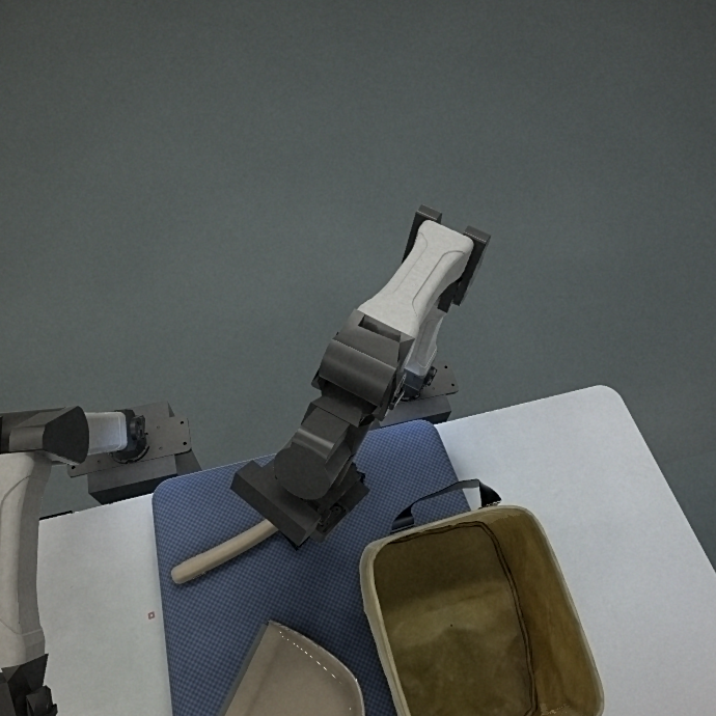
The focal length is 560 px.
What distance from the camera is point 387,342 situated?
532 millimetres

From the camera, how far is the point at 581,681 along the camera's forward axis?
0.646m

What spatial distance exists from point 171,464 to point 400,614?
0.454 metres

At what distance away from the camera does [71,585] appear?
800 mm

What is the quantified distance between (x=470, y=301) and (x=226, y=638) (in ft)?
4.946

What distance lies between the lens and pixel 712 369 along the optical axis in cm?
194.5

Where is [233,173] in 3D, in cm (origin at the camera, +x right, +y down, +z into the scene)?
(-48.4, -71.9, 223.2)

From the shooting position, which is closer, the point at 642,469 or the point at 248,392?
the point at 642,469

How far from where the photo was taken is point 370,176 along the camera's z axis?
2285 mm

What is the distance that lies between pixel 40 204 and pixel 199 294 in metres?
0.708

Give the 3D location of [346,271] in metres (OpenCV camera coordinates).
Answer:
(-0.042, -0.311, 2.035)

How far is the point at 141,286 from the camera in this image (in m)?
1.932

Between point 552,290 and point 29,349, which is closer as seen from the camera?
point 29,349

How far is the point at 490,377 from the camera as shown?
186.1 centimetres

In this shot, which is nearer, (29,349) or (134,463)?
(134,463)

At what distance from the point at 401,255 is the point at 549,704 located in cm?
161.6

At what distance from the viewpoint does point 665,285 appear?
2121 mm
